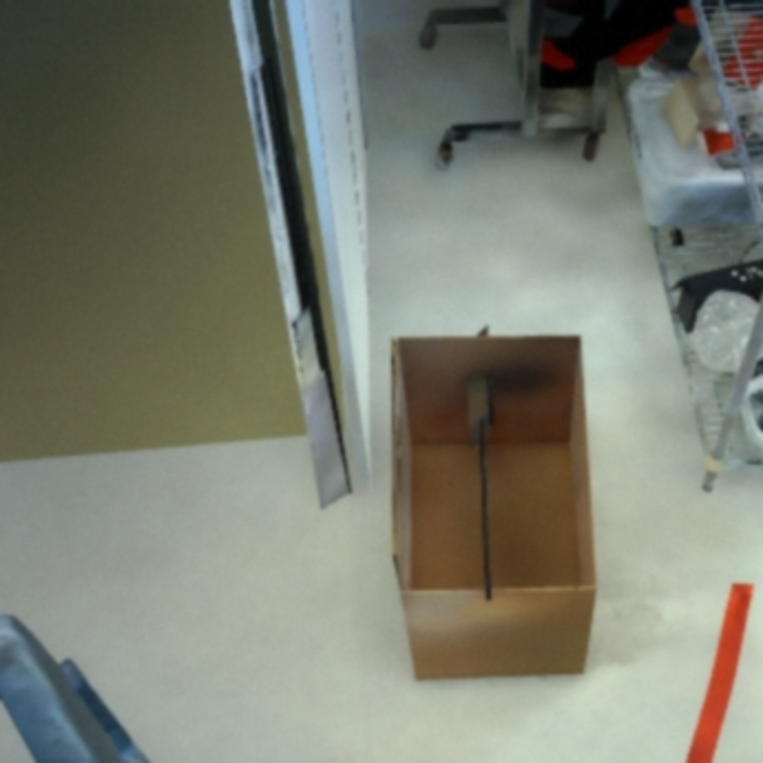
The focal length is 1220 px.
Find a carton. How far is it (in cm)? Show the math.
Pixel: (511, 531)
Edges: (482, 329), (499, 676)
Size in pixels = √((499 − 482)² + (676 − 329)²) = 347 px
Physical size ≈ 61.6 cm
Depth = focal length × physical size ÷ size in pixels = 1220 × 61.6 ÷ 347 = 216.6 cm
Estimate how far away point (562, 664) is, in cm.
215.6
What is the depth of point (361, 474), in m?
2.334
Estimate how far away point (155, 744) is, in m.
2.093
